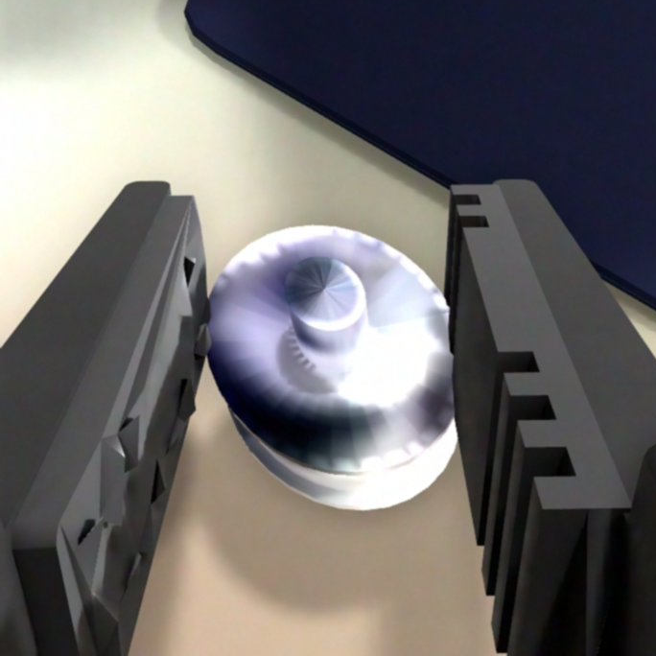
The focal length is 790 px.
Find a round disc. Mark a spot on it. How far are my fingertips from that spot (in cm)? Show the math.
Where the fingertips would meet: at (333, 265), depth ≈ 7.0 cm
Round disc: at (355, 411), depth ≈ 6.4 cm
Forward = object depth − fingertip depth = 6.4 − 7.0 = -0.6 cm
Right of the fingertips ≈ 0.2 cm
Down from the fingertips ≈ 1.2 cm
Straight-line distance = √(forward² + right² + down²) = √((-0.6)² + 0.2² + 1.2²) = 1.4 cm
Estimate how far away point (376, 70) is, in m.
0.11
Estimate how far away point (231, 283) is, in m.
0.07
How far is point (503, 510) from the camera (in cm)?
4.6
